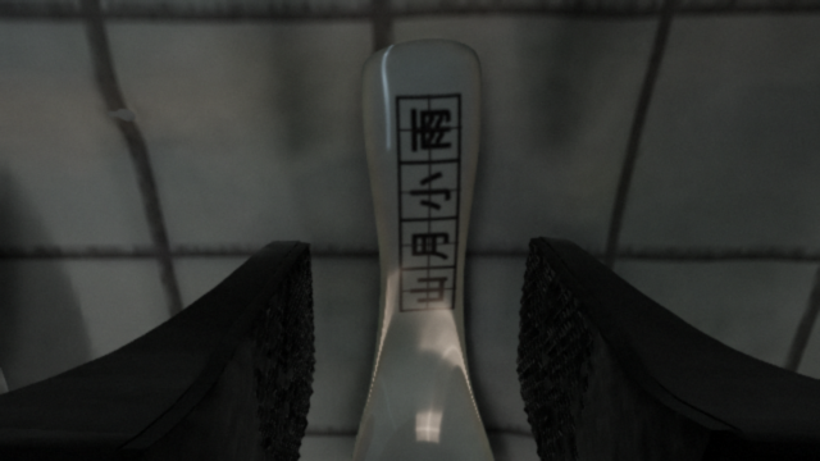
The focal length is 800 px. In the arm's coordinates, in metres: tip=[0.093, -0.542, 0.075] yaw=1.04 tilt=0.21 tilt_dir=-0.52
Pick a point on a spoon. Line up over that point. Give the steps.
Spoon: pixel (443, 117)
Spot straight below the gripper: (418, 255)
Gap right in the image ≈ 0.003 m
Gap up in the image ≈ 0.024 m
Image right, in the arm's axes = (cos(yaw), sin(yaw)) = (cos(1.04), sin(1.04)) = (0.506, 0.862)
Image up, in the arm's axes = (-sin(yaw), cos(yaw)) = (-0.862, 0.506)
Move = gap right · image right + gap up · image up = 0.003 · (0.506, 0.862) + 0.024 · (-0.862, 0.506) = (-0.019, 0.015) m
Goal = tip + move = (0.093, -0.542) + (-0.019, 0.015) = (0.074, -0.527) m
Distance to move = √((-0.019)² + 0.015²) = 0.024 m
Lined up before moving (within 0.02 m)? 0.024 ≥ 0.02, so no
